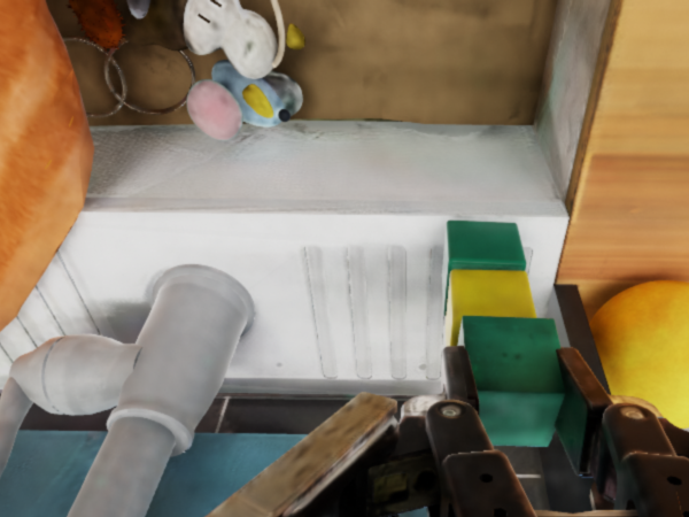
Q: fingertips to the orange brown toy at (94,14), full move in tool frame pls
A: 161 mm left / 111 mm up / 102 mm forward
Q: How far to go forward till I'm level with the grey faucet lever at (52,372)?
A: roughly 31 mm
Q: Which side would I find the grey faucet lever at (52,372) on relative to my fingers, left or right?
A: left
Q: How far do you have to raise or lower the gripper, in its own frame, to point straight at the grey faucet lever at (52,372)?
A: 17 mm down
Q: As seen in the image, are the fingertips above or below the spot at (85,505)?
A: above
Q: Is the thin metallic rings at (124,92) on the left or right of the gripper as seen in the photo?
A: left
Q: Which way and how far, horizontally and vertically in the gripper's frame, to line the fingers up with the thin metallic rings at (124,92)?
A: 179 mm left / 82 mm up
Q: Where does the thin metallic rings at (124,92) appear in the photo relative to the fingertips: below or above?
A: above
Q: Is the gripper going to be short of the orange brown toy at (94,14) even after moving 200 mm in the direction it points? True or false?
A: false
